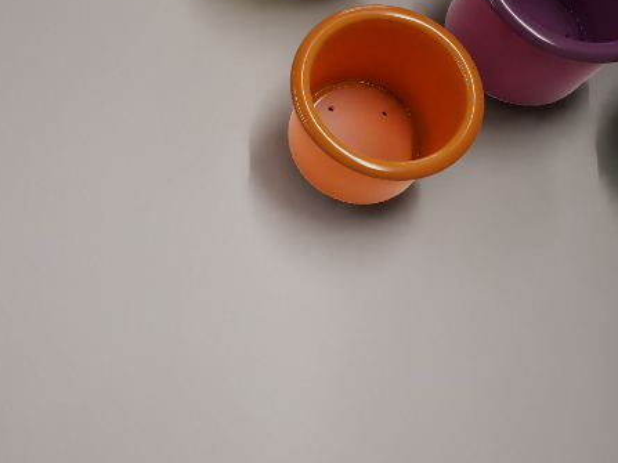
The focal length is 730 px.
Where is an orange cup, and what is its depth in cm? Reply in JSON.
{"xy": [409, 44], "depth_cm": 20.2}
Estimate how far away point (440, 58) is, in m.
0.20
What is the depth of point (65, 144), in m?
0.21
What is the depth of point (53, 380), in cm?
19.1
